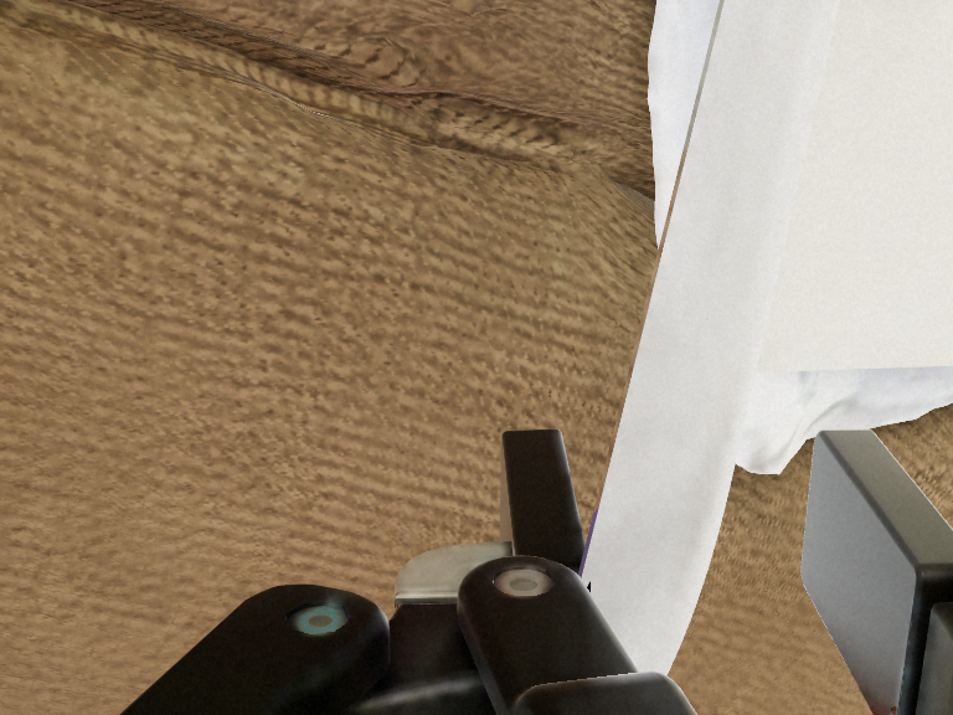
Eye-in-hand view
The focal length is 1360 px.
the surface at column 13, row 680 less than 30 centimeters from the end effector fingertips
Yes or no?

Yes

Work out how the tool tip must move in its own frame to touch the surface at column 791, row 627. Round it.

Right: 6 centimeters, then down: 10 centimeters, then forward: 14 centimeters

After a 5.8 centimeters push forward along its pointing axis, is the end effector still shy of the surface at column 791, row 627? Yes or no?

Yes

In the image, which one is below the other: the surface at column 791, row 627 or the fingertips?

The surface at column 791, row 627

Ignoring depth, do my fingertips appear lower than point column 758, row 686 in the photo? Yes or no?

No

